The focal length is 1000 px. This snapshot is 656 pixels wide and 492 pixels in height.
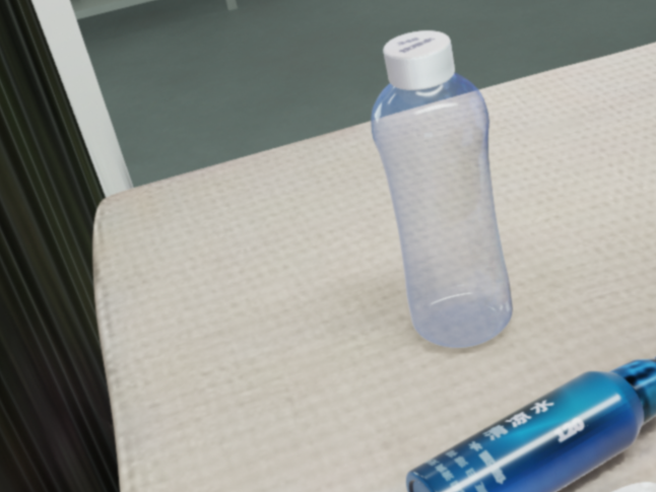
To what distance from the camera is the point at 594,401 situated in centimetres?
42.1

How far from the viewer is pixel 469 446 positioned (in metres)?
0.412

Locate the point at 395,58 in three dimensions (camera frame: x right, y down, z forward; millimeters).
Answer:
(31, -83, 452)

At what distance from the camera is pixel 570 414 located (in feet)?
1.370

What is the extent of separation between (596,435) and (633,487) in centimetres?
2.8

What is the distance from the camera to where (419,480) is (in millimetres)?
404

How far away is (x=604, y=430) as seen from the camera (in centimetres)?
41.7

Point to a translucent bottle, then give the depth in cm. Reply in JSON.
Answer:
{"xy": [449, 196], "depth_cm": 47.4}

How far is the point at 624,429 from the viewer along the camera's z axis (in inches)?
16.58

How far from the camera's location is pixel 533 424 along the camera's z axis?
1.362 ft

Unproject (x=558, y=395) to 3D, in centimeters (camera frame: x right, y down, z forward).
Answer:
(10.2, 6.5, 42.8)

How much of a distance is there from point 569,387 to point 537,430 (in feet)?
0.100

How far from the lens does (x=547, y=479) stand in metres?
0.408
